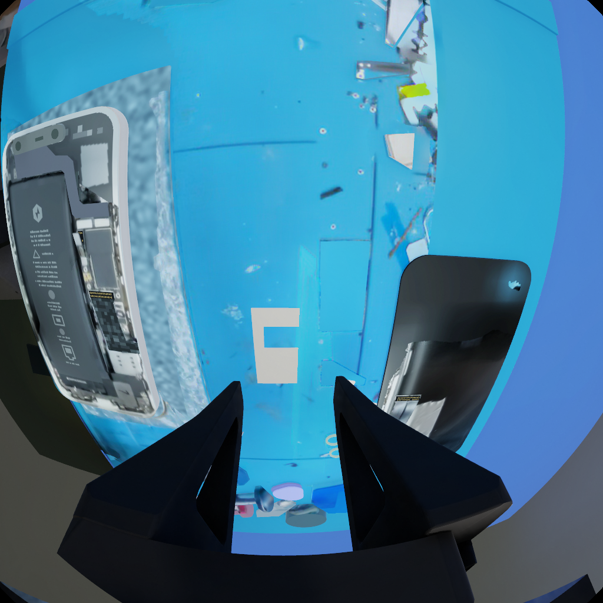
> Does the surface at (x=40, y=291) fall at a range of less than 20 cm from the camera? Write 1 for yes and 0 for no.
1
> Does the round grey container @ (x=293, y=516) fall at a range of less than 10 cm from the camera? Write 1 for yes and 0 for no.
0
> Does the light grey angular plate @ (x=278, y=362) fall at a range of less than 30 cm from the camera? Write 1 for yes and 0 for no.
1
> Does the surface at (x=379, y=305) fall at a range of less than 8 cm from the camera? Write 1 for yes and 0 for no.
0
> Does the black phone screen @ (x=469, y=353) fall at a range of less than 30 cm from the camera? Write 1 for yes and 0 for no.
1
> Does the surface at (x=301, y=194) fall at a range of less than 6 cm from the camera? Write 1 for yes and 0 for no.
0
